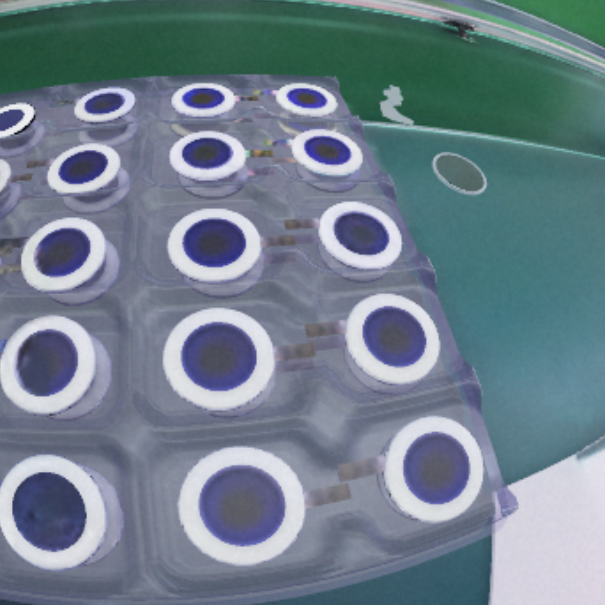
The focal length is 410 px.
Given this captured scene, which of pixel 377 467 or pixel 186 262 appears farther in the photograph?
pixel 186 262

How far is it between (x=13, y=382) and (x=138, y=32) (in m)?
0.40

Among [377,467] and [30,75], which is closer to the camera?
[377,467]

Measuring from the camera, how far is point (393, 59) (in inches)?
15.42

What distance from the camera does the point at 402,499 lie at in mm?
133

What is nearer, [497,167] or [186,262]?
[186,262]

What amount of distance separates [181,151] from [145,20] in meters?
0.32

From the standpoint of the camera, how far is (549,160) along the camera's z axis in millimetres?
336

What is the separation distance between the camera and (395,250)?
0.633 ft

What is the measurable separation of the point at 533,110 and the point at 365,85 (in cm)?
22.6

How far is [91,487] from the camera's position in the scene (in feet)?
0.38

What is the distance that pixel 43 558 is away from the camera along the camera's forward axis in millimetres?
99

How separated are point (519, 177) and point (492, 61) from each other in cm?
29.1

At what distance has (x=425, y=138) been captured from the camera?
1.014 feet

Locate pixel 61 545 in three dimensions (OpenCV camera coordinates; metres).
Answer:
(-0.078, 0.084, 0.103)

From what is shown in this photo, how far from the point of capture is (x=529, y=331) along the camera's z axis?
0.730 feet

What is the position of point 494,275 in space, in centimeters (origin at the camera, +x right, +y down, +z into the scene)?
(12.3, -1.5, 24.1)
